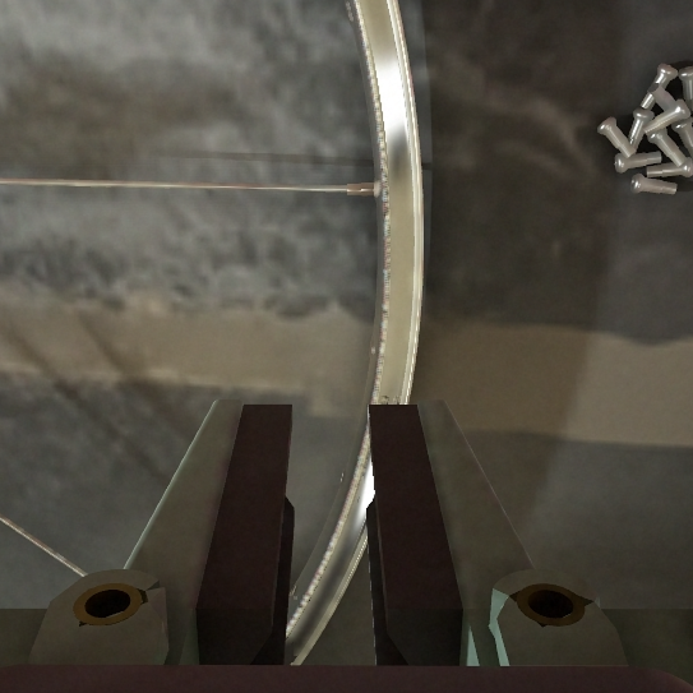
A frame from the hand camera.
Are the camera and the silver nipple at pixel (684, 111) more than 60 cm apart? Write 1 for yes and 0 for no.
0
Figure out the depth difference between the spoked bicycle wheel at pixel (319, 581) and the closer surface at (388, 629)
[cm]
22.5 cm.
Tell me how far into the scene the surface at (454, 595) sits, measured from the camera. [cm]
8.7 cm.
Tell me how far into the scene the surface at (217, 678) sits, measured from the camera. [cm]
2.4 cm.
